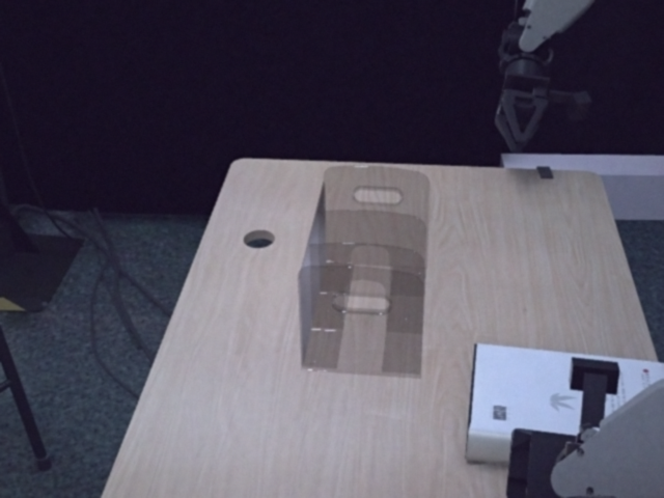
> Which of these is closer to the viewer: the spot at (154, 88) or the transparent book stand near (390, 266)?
the transparent book stand near (390, 266)
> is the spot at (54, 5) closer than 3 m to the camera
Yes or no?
yes
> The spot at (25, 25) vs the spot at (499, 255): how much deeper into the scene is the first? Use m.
around 1.11 m
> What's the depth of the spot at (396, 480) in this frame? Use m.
around 0.98 m
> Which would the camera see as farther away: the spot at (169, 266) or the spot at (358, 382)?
the spot at (169, 266)
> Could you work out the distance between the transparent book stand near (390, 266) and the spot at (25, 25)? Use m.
around 1.68 m
